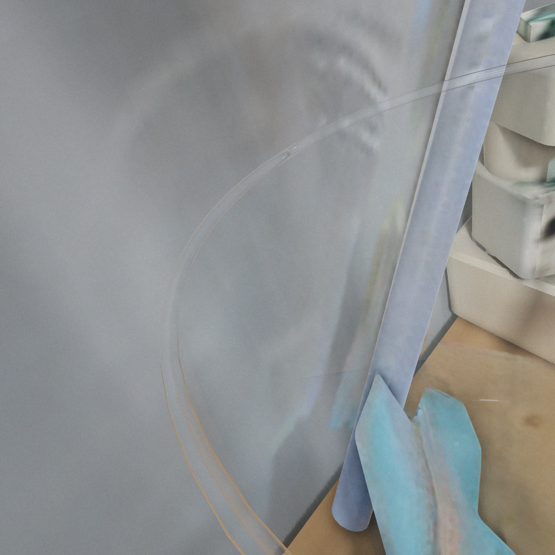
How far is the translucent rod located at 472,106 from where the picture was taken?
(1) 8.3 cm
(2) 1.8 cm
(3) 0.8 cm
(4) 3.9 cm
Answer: 1
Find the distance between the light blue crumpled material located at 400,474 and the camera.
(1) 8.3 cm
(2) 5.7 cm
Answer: 1
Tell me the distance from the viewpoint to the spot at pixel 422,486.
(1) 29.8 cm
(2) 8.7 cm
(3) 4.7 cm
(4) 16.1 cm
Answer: 2
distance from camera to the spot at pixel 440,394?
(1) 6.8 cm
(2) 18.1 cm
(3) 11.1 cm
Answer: 3
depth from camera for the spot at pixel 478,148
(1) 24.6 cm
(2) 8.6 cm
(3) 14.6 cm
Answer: 2
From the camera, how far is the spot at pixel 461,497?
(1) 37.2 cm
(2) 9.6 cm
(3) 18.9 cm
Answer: 2
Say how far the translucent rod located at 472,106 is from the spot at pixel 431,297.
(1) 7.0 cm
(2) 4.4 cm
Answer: 2
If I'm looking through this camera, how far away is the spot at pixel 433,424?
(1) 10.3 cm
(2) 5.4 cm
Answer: 1
